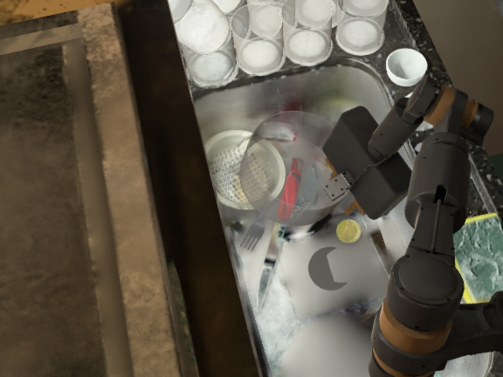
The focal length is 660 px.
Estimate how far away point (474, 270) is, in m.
0.880
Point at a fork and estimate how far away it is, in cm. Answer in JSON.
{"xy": [256, 227], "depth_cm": 113.8}
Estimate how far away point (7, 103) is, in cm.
47.8
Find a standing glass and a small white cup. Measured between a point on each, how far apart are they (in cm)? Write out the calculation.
Standing glass: pixel (261, 27), depth: about 108.8 cm
Small white cup: pixel (400, 64), depth: about 107.3 cm
Difference across the image: about 23.4 cm
Depth difference = 108.8 - 107.3 = 1.5 cm
Straight-line distance = sqrt(difference across the image^2 + depth difference^2) = sqrt(23.4^2 + 1.5^2) = 23.4 cm
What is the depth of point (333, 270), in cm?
111.2
